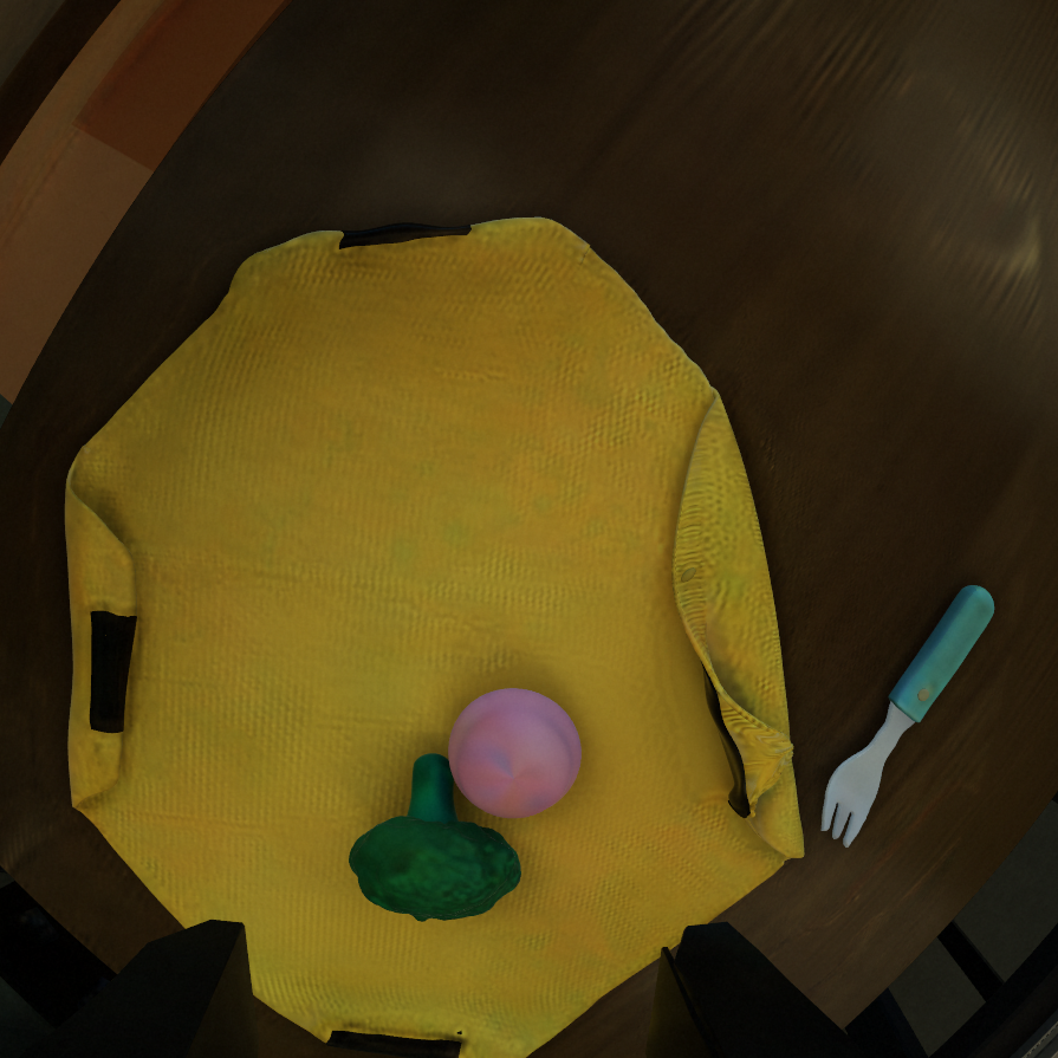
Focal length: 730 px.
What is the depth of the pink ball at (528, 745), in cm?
22.7
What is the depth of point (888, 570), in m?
0.22
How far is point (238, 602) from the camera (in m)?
0.26
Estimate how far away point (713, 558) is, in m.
0.23
